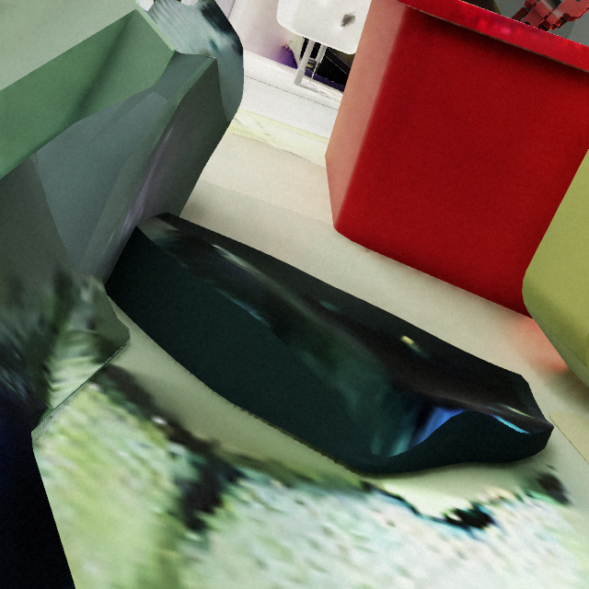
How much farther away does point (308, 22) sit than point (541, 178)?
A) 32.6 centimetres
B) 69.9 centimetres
B
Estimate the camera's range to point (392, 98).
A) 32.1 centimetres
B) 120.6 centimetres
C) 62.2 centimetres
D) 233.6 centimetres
C
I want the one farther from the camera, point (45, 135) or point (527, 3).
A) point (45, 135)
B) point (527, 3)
B
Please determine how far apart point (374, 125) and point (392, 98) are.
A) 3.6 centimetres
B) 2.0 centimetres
B
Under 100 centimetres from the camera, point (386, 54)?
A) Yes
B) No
A
